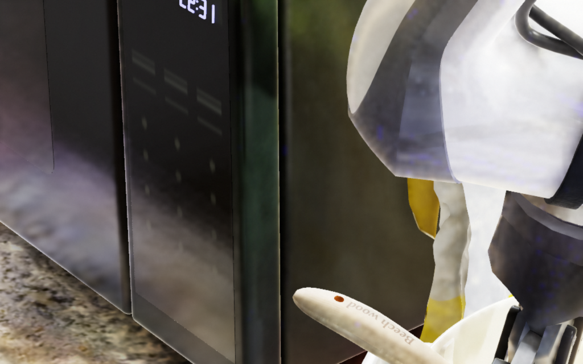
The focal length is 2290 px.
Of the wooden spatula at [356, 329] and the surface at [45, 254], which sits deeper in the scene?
surface at [45, 254]
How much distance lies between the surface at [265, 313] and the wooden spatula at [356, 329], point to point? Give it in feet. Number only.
0.8
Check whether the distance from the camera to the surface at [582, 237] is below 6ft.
yep
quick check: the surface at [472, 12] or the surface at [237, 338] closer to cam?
surface at [472, 12]
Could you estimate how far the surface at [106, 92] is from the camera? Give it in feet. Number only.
4.8
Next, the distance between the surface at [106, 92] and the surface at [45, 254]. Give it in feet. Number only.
0.6
